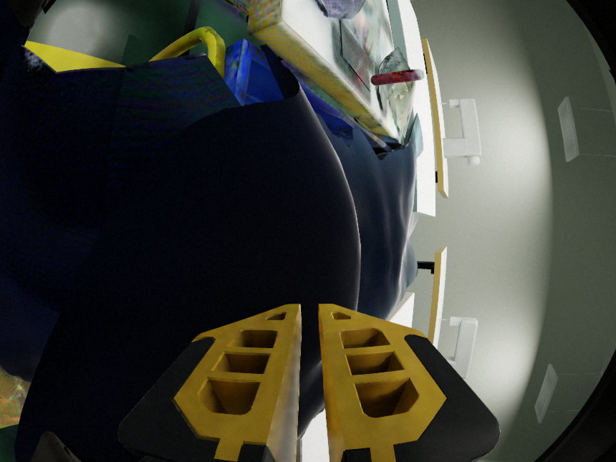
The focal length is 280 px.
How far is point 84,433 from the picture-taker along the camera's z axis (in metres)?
0.07

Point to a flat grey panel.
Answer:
(354, 56)

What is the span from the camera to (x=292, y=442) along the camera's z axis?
6.2 centimetres

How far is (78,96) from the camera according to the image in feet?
0.44

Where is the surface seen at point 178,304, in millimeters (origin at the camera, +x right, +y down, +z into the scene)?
(-52, 29, 102)

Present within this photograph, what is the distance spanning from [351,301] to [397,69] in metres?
0.53

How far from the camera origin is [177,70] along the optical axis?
0.505 feet

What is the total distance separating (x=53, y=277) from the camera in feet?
0.44

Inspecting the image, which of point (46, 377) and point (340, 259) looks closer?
point (46, 377)

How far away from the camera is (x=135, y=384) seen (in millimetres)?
88

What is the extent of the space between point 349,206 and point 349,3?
0.32 m

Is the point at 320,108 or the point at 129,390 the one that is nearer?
the point at 129,390

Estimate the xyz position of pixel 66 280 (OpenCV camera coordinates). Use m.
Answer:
(-0.164, 0.034, 0.138)

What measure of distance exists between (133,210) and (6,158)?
6.76 inches

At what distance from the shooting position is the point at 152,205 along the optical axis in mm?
98

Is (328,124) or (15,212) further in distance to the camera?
(328,124)

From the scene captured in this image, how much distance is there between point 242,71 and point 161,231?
0.666ft

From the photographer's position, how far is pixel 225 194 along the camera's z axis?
11.7 cm
